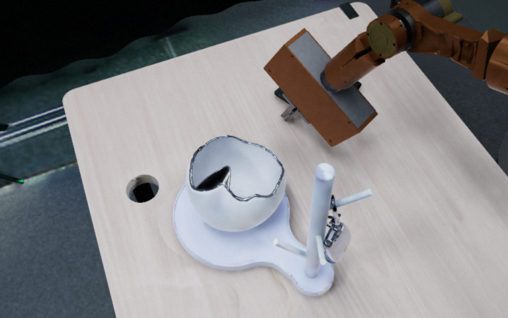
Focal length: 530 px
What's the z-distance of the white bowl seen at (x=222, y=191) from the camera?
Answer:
66.1 cm
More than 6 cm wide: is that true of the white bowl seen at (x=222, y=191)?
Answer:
yes
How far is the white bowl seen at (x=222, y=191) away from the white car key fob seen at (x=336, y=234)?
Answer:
15.4 cm
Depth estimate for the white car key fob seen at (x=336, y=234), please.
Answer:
59.4 cm
